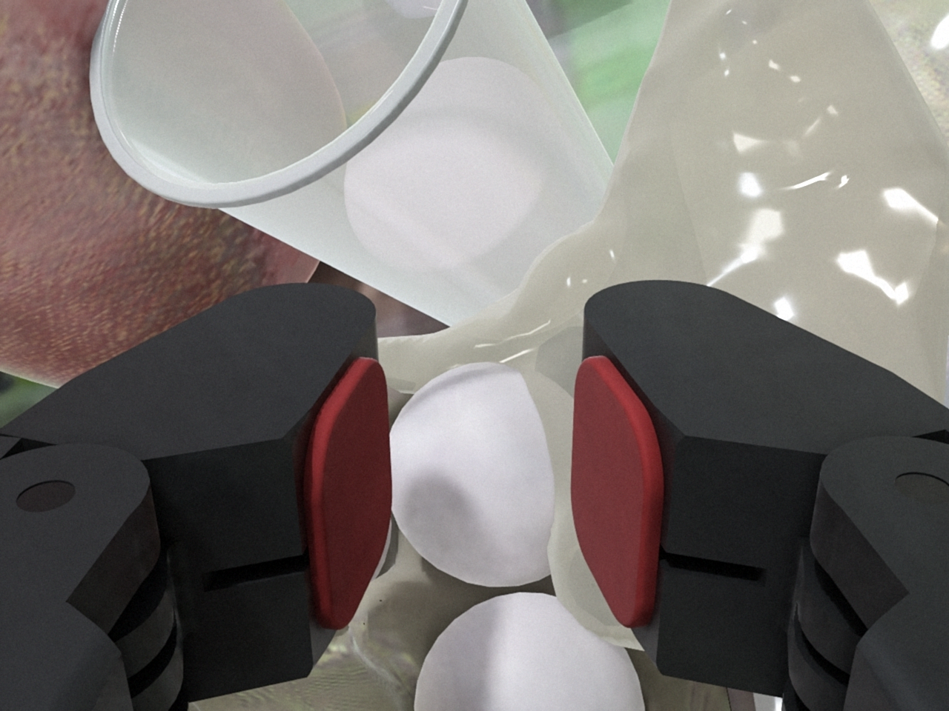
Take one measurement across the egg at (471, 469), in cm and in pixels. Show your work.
True span: about 4.4 cm
Edges: (469, 363), (475, 584)
Span in the image = sqrt((475 - 469)^2 + (584 - 363)^2) = 221 px
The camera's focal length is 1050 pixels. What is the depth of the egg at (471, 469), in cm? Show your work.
Distance = focal length * true span / span in the image = 1050 * 4.4 / 221 = 20.9 cm
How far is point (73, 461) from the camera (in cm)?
11.7
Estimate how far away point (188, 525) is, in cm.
12.6
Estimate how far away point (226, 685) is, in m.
0.138
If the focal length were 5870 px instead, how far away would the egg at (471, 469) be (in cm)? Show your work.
Distance = focal length * true span / span in the image = 5870 * 4.4 / 221 = 116.9 cm
